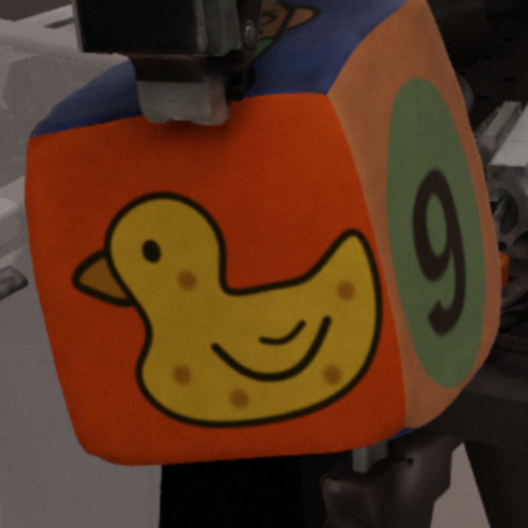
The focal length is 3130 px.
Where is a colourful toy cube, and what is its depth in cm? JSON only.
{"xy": [360, 248], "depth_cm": 65.0}
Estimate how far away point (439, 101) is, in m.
0.690
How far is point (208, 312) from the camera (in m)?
0.664
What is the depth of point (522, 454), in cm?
126.8
